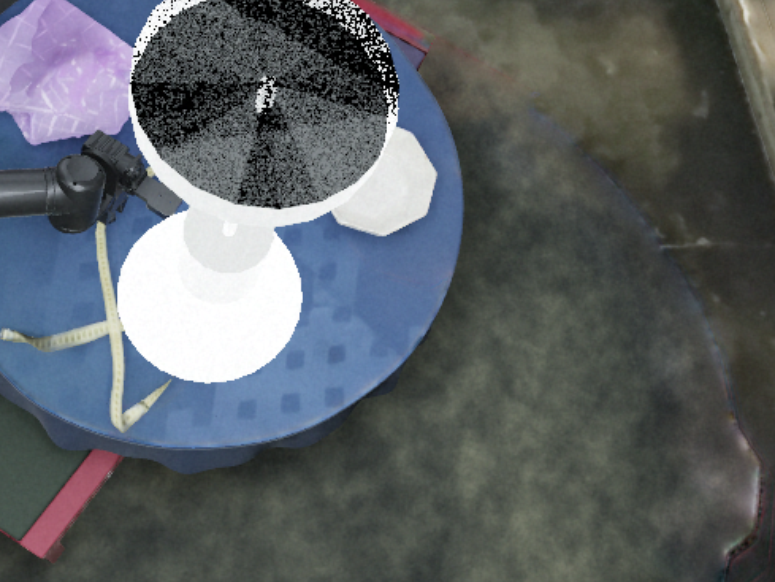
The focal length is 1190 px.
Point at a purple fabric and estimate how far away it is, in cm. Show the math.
Position in the image: (72, 92)
Edges: (20, 130), (100, 24)
Apparent span = √((100 - 20)² + (130 - 24)²) = 133 px
Actual span ≈ 25.2 cm
Depth = focal length · actual span / apparent span = 1190 · 25.2 / 133 = 225.5 cm
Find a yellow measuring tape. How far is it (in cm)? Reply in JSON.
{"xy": [80, 335], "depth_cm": 212.1}
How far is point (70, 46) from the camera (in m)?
2.25
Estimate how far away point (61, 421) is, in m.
2.10
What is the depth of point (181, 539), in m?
2.76
